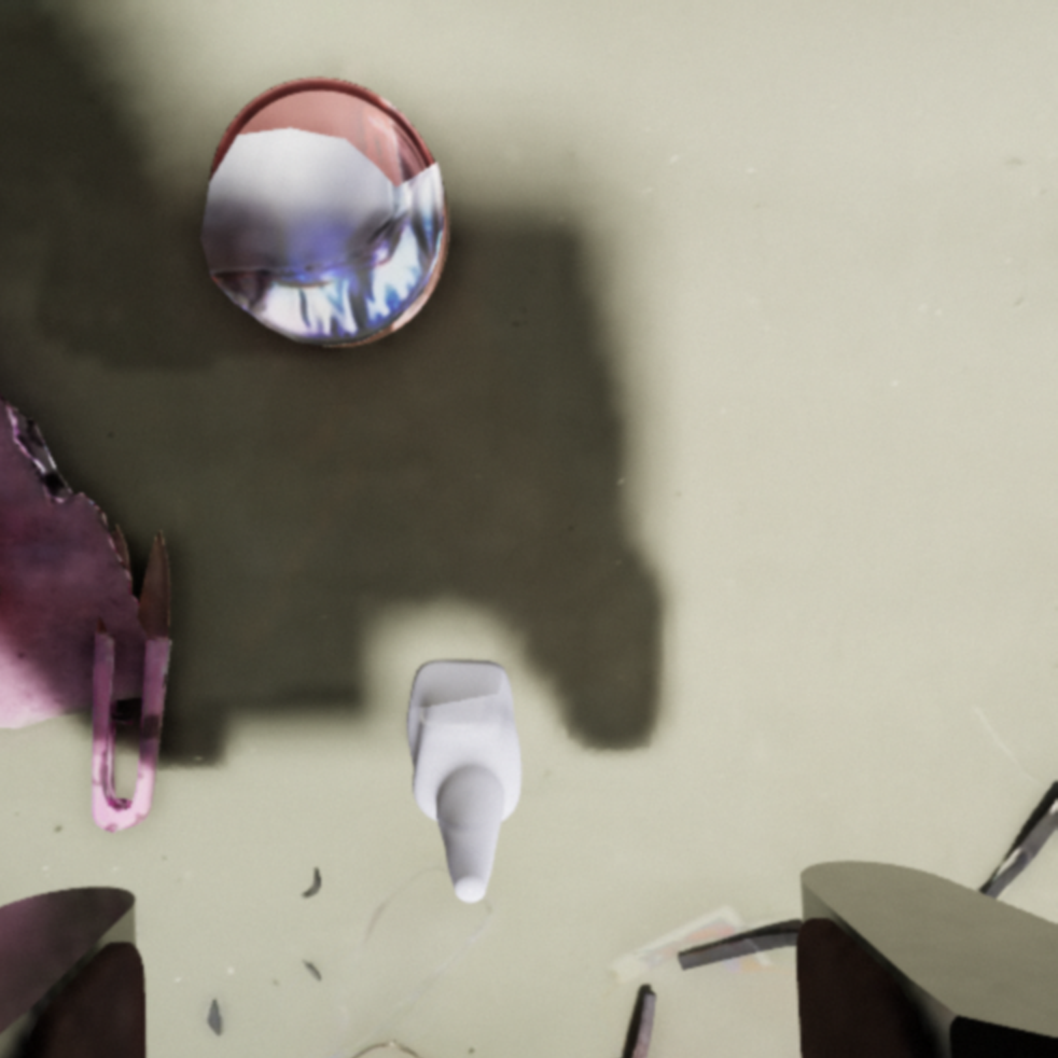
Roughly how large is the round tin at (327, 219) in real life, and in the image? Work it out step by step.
True size: about 6.3 cm
Endpoints: (309, 342), (348, 82)
Size in the image = sqrt((348 - 309)^2 + (342 - 82)^2) = 263 px
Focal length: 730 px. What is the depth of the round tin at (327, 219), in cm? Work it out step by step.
Depth = focal length * true size / size in the image = 730 * 6.3 / 263 = 17.5 cm
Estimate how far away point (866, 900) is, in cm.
9.8
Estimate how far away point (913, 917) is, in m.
0.092
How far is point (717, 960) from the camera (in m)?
0.250
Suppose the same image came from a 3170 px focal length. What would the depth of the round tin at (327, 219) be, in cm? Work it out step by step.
Depth = focal length * true size / size in the image = 3170 * 6.3 / 263 = 75.9 cm
